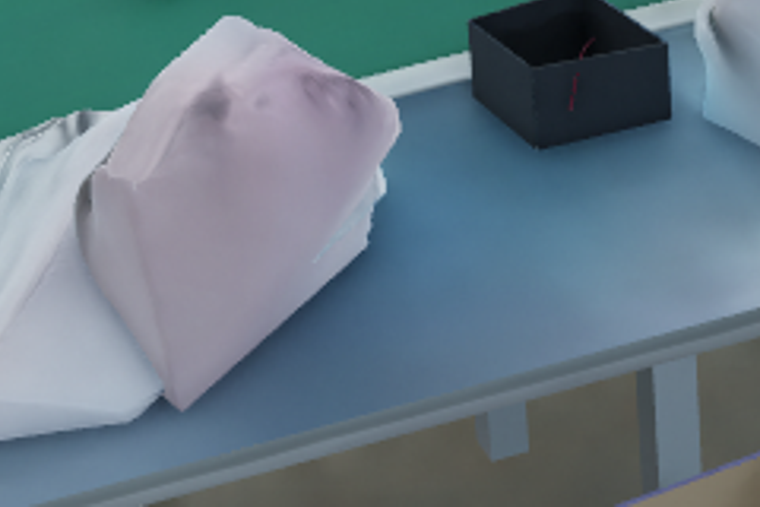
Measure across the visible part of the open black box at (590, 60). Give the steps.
Actual size: about 16.8 cm
Endpoints: (472, 88), (668, 42)
Size in pixels = sqrt((668 - 472)^2 + (88 - 42)^2) = 201 px
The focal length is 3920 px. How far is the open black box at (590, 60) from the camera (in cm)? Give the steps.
Depth = focal length * actual size / size in pixels = 3920 * 16.8 / 201 = 327.6 cm
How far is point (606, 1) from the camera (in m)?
3.122
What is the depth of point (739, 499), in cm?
278.2
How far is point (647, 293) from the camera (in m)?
2.882
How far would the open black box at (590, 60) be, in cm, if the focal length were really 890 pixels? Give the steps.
Depth = focal length * actual size / size in pixels = 890 * 16.8 / 201 = 74.4 cm
